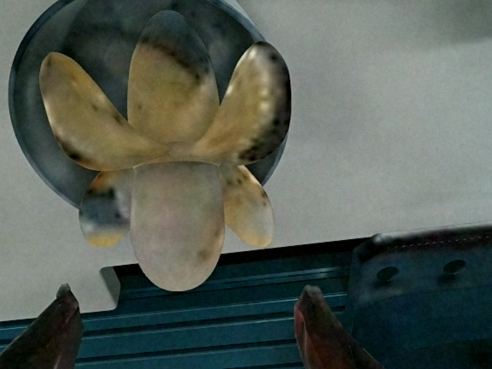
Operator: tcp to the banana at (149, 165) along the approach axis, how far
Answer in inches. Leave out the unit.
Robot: 1.5
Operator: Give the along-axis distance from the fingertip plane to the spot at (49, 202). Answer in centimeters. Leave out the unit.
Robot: 11.9
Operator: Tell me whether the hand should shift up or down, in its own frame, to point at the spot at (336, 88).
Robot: up
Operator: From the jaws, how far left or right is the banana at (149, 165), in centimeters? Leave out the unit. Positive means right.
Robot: -1.6
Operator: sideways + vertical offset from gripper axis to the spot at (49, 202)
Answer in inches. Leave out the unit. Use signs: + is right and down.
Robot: [-3.8, 1.3]
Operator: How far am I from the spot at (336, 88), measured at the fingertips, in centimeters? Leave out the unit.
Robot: 13.7
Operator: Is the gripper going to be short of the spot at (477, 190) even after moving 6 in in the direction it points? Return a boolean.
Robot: false
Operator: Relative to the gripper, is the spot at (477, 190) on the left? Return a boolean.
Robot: false
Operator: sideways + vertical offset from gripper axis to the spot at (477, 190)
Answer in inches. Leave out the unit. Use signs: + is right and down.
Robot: [7.2, 0.9]
